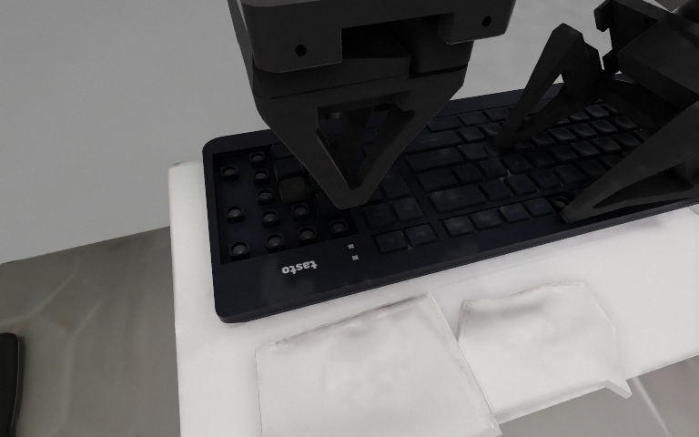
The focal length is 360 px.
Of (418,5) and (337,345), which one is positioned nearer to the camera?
(418,5)

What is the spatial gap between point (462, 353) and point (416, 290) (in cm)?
4.1

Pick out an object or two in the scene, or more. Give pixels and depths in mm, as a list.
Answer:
- white irregular sheet (557, 353): 173 mm
- dark grey keycap (291, 186): 232 mm

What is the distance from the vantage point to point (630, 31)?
216 millimetres

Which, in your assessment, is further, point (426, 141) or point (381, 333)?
point (426, 141)

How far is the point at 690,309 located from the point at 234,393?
24.2 centimetres

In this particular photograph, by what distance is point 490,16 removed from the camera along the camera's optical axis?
8.5 centimetres

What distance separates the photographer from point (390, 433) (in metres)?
0.150

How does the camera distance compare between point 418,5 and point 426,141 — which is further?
point 426,141

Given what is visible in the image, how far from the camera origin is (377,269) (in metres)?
0.193

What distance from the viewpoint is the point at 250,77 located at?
104 mm

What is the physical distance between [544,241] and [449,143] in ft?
0.310

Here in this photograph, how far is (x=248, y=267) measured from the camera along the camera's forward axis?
19.3 cm

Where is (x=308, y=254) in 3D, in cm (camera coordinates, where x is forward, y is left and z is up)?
(19.9, 2.2, -2.0)

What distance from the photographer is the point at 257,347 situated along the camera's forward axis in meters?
0.179

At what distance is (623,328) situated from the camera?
189 millimetres

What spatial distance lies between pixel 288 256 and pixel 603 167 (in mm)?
222

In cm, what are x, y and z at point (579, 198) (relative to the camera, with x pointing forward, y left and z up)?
(20.2, -12.9, 1.1)
